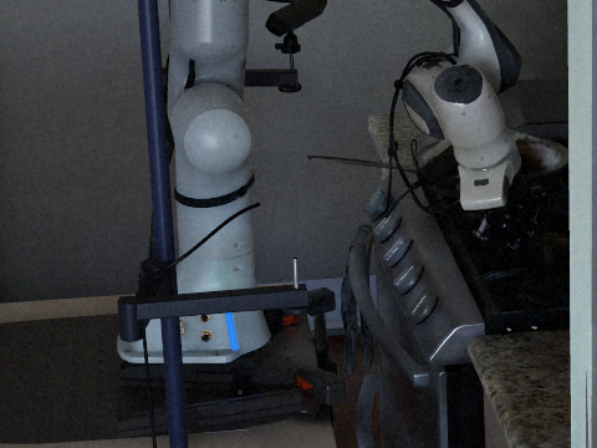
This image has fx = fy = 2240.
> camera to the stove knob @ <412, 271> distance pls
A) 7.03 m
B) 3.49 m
B)
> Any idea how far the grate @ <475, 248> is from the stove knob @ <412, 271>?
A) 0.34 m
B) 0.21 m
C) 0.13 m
C)
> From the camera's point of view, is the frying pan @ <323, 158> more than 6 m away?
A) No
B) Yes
A)
